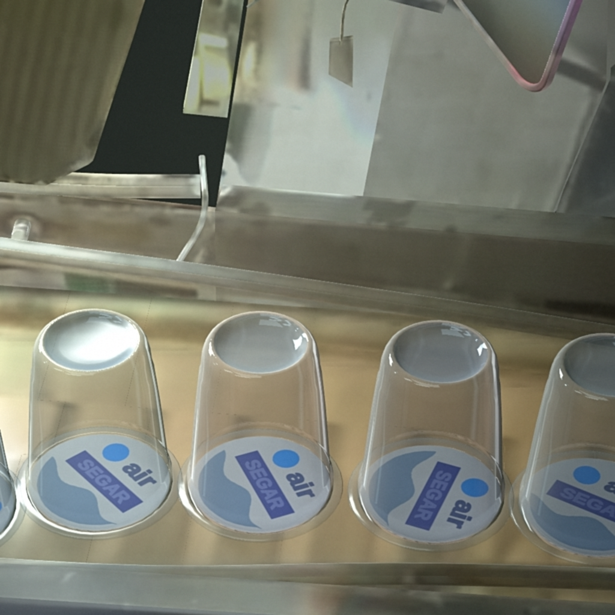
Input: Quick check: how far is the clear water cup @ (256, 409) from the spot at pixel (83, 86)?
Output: 0.153 m or so.
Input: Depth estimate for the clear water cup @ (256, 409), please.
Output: About 0.898 m.
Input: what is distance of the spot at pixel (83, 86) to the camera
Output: The spot at pixel (83, 86) sits about 0.871 m away.
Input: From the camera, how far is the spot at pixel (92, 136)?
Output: Depth: 0.875 m.
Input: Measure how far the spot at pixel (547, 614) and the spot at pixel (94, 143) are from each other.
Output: I get 0.268 m.
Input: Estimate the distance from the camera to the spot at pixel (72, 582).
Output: 0.886 m.
